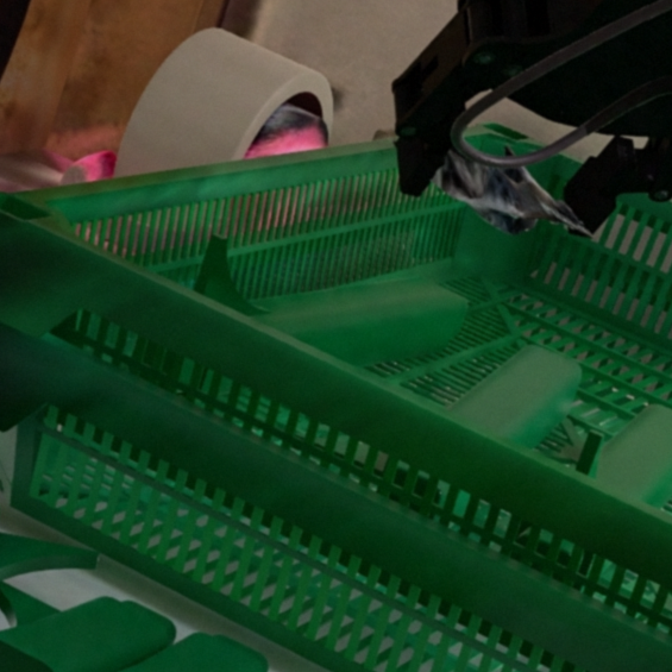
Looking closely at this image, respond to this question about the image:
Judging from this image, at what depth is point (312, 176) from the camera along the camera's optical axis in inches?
37.56

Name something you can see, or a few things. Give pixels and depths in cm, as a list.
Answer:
- crumpled patterned material (520, 202): 80.7 cm

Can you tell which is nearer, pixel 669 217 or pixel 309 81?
pixel 309 81

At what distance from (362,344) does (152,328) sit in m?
0.175

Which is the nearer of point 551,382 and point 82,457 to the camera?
point 82,457

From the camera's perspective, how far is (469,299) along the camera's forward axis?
106.9 centimetres

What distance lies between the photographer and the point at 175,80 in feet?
3.259

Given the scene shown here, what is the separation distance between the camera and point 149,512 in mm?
771

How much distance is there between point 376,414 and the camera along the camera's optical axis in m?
0.722

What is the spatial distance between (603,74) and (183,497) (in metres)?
0.170

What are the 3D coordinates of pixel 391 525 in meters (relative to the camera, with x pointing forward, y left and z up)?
(0.722, -0.015, -0.050)

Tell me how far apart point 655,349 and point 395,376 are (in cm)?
19.1

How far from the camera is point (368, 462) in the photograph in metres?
0.739

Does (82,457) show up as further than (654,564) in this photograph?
Yes

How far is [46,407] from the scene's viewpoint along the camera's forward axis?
30.92 inches

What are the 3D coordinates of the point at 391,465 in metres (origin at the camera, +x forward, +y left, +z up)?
(0.736, -0.015, -0.035)

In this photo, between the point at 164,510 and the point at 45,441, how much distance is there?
56mm

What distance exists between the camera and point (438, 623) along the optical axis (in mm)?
735
